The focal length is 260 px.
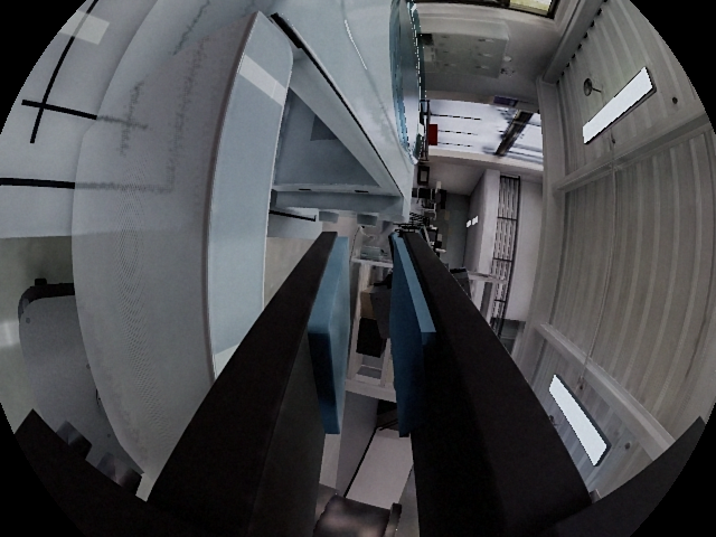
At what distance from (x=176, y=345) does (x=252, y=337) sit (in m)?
0.082

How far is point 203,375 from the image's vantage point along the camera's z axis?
8.0cm

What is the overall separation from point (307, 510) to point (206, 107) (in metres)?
0.108

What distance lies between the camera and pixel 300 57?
99mm

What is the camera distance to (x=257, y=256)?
9.5 cm

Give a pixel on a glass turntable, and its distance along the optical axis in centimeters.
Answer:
(401, 105), 20.3 centimeters

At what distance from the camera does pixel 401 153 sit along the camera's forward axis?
0.335 meters

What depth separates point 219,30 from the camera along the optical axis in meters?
0.064

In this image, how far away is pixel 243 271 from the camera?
88mm

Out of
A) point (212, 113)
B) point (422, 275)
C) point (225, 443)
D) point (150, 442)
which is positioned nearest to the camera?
point (225, 443)

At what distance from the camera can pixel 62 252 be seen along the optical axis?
48.1 cm

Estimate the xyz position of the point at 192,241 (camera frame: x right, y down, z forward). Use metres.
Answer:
(-0.053, -0.009, 0.073)

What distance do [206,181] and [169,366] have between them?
0.079 m

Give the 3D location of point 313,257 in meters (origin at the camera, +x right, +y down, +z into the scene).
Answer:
(-0.009, -0.002, 0.052)

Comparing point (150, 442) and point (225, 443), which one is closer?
point (225, 443)

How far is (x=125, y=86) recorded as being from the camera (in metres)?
0.110

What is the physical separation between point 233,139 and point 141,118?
7.5 cm

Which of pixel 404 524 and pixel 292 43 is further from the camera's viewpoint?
pixel 404 524
